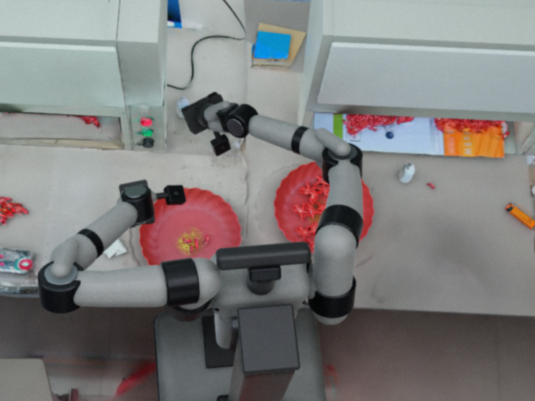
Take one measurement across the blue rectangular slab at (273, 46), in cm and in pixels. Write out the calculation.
Physical span ≈ 8.9 cm
Opposite edges: (256, 44), (288, 48)
Span in pixels = √((288 - 256)² + (48 - 44)²) = 32 px
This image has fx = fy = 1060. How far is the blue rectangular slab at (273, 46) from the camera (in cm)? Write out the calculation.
Distance from the camera = focal length · physical span / span in pixels = 1060 · 8.9 / 32 = 294.8 cm
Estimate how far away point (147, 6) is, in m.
2.210
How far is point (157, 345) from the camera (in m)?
3.066
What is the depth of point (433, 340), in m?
3.278
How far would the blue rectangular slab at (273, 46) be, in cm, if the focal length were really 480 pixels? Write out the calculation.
Distance from the camera = focal length · physical span / span in pixels = 480 · 8.9 / 32 = 133.5 cm
